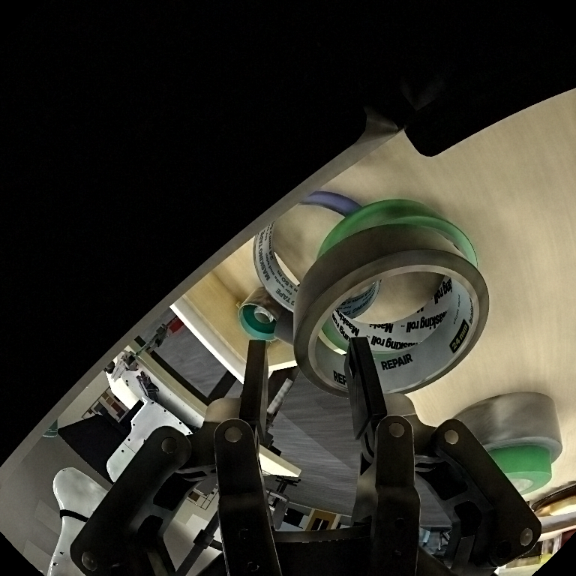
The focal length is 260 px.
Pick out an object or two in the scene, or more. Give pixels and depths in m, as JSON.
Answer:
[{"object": "dark grey tape", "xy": [400, 245], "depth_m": 0.084}]

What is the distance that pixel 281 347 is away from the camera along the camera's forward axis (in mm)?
457

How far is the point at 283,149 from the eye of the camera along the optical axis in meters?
0.084

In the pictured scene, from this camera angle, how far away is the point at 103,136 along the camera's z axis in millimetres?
37

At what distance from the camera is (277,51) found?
10.6 cm

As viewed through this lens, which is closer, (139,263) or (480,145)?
(139,263)

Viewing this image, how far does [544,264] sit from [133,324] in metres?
0.199

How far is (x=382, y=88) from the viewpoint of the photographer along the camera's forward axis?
0.201 feet

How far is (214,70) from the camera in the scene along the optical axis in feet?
0.254

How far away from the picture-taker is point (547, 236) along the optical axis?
9.8cm

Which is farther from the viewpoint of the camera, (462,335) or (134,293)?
(462,335)

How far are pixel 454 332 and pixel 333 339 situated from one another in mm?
67

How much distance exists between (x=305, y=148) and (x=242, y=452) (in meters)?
0.112

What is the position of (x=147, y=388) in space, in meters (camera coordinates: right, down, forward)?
(-0.342, 0.246, 0.536)

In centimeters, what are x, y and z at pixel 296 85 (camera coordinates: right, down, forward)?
(0.5, -11.6, 11.7)

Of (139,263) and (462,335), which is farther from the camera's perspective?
(462,335)

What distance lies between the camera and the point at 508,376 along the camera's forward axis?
6.24 inches

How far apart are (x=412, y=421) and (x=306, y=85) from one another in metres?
0.167
